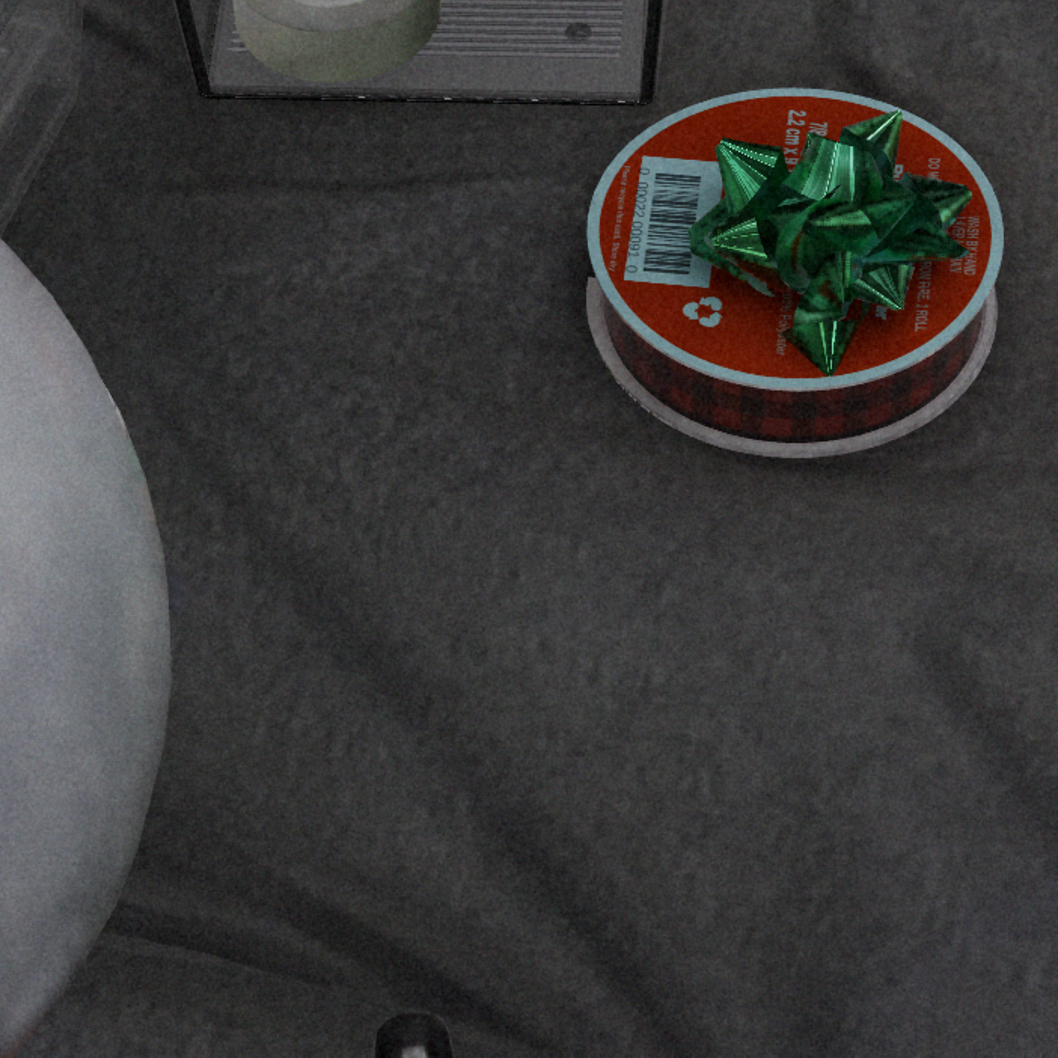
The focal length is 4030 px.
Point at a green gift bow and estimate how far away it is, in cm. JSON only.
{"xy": [861, 234], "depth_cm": 93.8}
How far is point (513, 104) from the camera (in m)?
1.03
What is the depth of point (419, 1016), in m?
0.80
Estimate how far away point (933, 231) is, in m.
0.94
